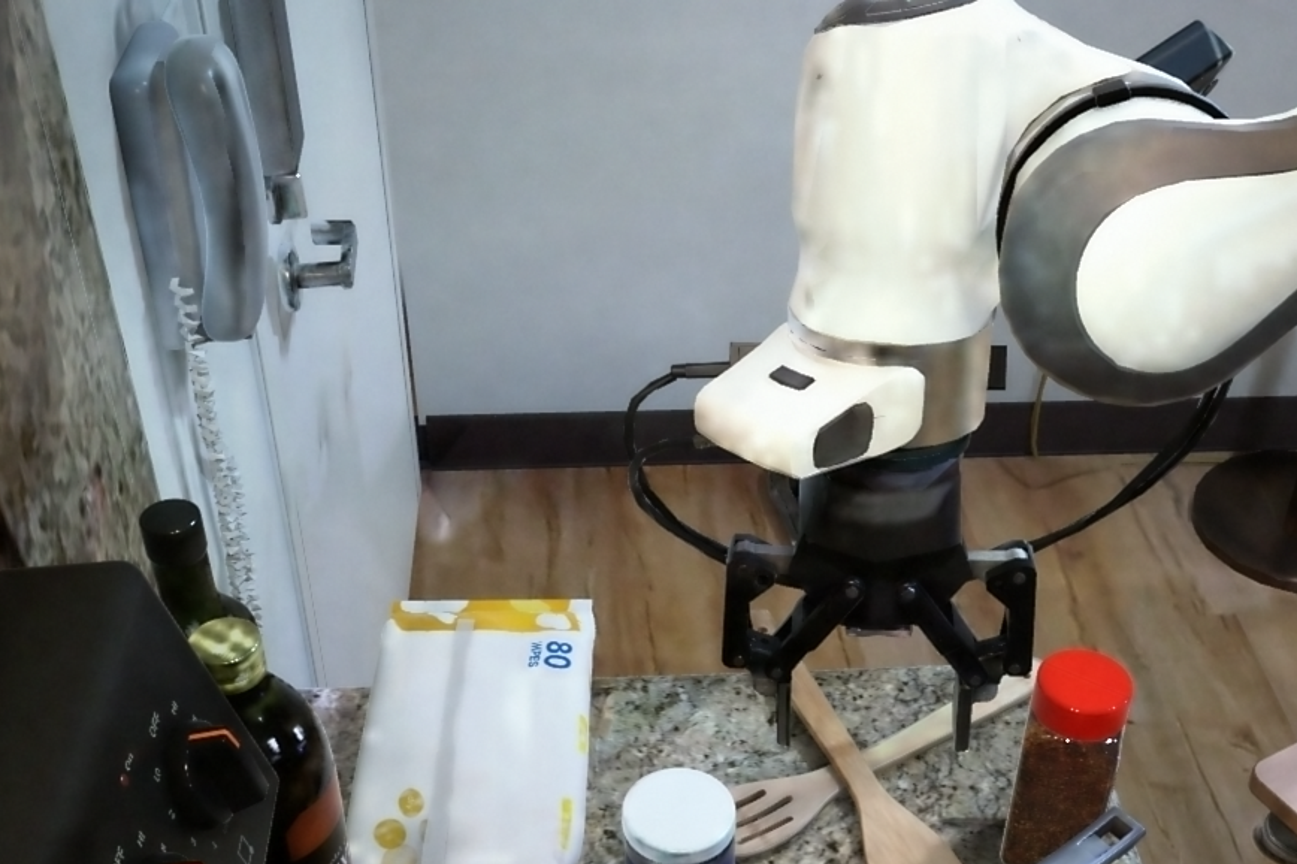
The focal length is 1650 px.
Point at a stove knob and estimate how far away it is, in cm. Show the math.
Pixel: (214, 794)
Opposite edges: (181, 722), (232, 813)
Span in the image = sqrt((232 - 181)^2 + (813 - 722)^2) = 104 px
True span ≈ 4.5 cm
Depth = focal length * true span / span in the image = 1650 * 4.5 / 104 = 71.4 cm
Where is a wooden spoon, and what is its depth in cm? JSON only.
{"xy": [895, 863], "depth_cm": 101.7}
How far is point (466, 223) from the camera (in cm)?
250.9
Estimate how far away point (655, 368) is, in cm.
269.8
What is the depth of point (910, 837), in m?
1.034
